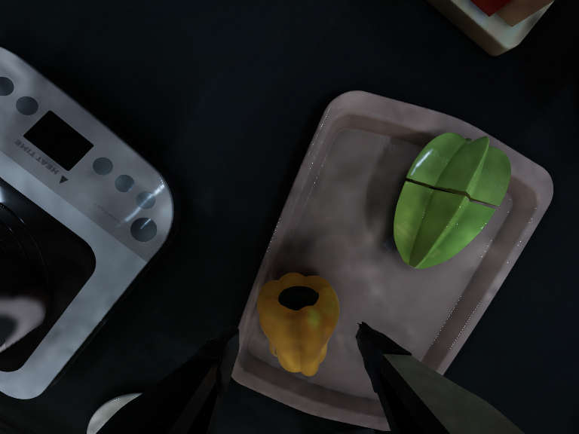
Tell me how far into the scene the green toy vegetable at (427, 207) sits, measured from the camera. (Unit: centimeters) No need to be exact. Judging by eye, the green toy vegetable at (427, 207) is 13 cm from the camera.
What depth would a depth sensor at the camera report for the toy food at (292, 306)? (Unit: centimeters) No need to be exact. From the lens, the toy food at (292, 306) is about 14 cm away.
How far away from the viewer does the surface at (321, 262) sit? (Unit: centimeters) No need to be exact. The depth of the surface at (321, 262) is 17 cm.
Tell me the distance from the viewpoint to the surface at (111, 195). (Unit: centimeters) No need to be exact. The depth of the surface at (111, 195) is 14 cm.
Going by depth from the camera, is the surface at (452, 158) the nearer one relative to the surface at (148, 93)? Answer yes or no. yes
Need depth of the surface at (305, 207) from the camera. (Unit: centimeters) No need to be exact. The estimated depth of the surface at (305, 207) from the camera is 16 cm.
How far is the surface at (286, 85) from me, looking through this camera? (Unit: centimeters) No need to be exact. From the lens, the surface at (286, 85) is about 15 cm away.
